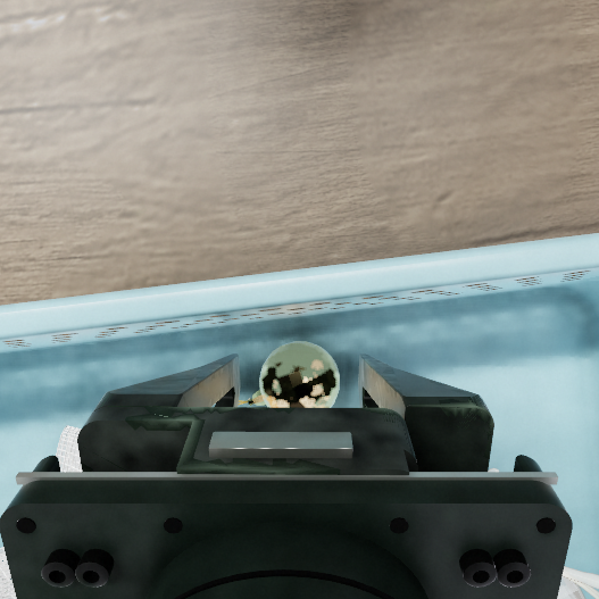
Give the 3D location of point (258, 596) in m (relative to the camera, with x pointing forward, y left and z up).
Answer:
(0.083, 0.006, -0.045)

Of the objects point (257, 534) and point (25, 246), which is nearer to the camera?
point (257, 534)

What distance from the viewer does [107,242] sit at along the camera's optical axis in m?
0.212

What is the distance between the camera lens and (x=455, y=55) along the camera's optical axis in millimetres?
204

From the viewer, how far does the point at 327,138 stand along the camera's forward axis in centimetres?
20.7

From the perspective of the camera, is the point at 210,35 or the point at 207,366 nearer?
the point at 207,366

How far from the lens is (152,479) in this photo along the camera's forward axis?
3.90 inches

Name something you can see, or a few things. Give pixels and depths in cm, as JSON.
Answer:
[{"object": "small gold ball ornament", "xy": [296, 373], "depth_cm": 18.7}]

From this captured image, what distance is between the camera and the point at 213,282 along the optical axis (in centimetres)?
13.0

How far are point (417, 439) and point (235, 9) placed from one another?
6.95 inches

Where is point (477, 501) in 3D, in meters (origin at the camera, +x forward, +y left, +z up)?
(0.094, -0.031, -0.035)

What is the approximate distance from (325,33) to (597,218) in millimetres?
133

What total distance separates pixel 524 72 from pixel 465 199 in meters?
0.056

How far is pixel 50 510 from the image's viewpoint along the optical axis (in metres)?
0.095

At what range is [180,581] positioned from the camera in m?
0.092

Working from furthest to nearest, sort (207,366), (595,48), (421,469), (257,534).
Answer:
(595,48) > (207,366) > (421,469) > (257,534)

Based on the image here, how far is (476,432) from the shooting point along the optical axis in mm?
120

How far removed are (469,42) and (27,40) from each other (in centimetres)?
17.7
